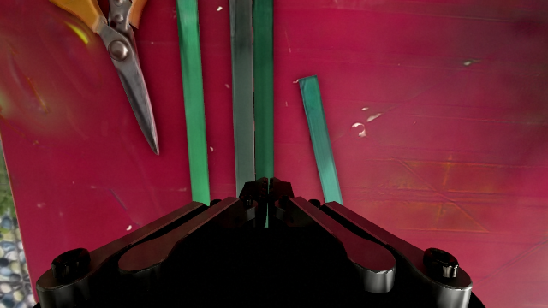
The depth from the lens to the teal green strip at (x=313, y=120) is 163 mm.
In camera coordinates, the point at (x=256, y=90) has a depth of 158 mm.
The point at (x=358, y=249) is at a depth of 45 mm.
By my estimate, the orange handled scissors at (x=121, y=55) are 145 mm from the camera.
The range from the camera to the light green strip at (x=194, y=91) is 157 mm.
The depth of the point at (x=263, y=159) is 168 mm.
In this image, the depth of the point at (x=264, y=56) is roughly 153 mm.
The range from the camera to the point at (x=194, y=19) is 148 mm.
